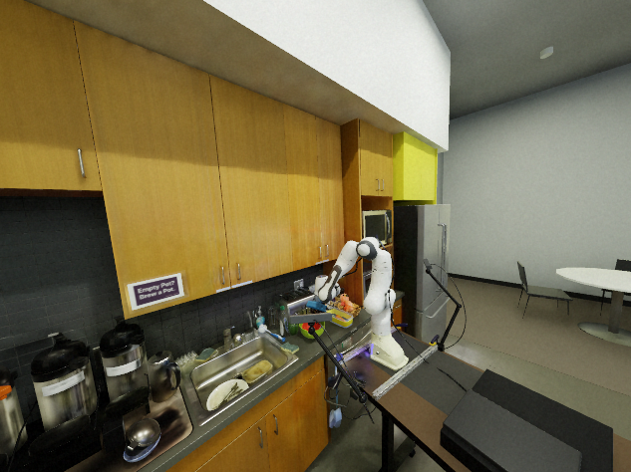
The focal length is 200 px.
The camera's distance to the cabinet door seen at [308, 416] is greater than its distance to the silver metal pitcher seen at [169, 375] by 0.27 m.
The distance between the camera and the surface at [422, 181] comes out to 2.36 m.
The real-world distance between the silver metal pitcher seen at [169, 375] and the cabinet door seen at [308, 416] is approximately 0.87 m.
The range from the camera to the surface at [66, 139] is 0.75 m.
The z-distance from the camera to the surface at [235, 314] is 1.52 m.
The camera is separated from the surface at [440, 316] by 2.49 m.
Of the surface at [201, 385] and the surface at [92, 327], the lower depth value goes to the surface at [92, 327].
